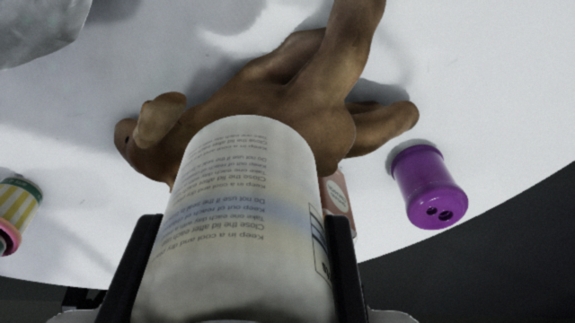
- Which of these is nearer to the robot's fingertips: the pink-lidded modeling clay tub @ x=21, y=206 or the purple plastic container @ x=415, y=161?
A. the purple plastic container
B. the pink-lidded modeling clay tub
- A
